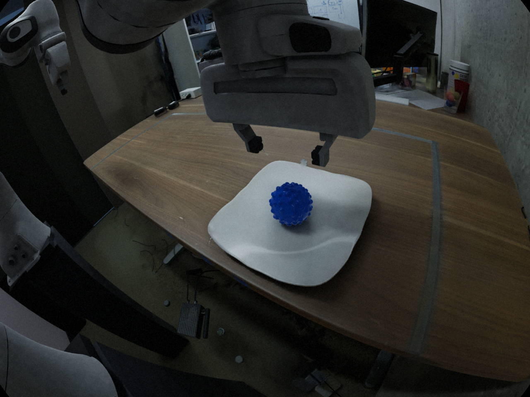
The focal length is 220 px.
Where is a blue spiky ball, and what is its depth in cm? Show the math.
Location: (292, 199)
Edge pixels: (287, 181), (295, 224)
Size in the image = √((295 - 287)² + (224 - 181)²) = 44 px
True size ≈ 6.1 cm
Depth = focal length × true size / size in the image = 220 × 6.1 / 44 = 30.5 cm
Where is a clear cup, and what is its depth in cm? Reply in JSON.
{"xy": [449, 96], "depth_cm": 62.3}
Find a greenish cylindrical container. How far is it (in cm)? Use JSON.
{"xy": [430, 73], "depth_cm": 79.8}
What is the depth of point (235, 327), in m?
1.010
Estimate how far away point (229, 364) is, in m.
0.862
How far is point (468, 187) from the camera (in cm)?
30.5
